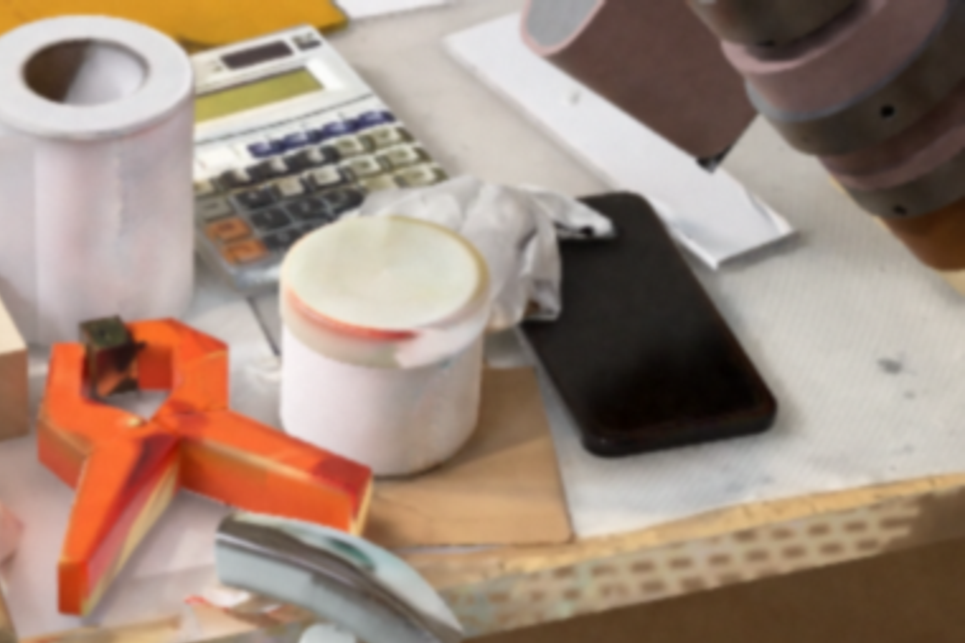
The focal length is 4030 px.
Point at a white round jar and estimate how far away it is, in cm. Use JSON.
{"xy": [397, 415], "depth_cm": 143.2}
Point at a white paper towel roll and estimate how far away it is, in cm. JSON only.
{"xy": [59, 146], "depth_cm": 146.1}
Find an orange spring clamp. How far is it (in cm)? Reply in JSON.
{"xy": [133, 453], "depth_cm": 142.3}
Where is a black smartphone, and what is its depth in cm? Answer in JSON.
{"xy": [648, 369], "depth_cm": 149.0}
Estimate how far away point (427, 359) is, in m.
1.418
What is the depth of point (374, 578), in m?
1.343
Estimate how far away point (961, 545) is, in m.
2.472
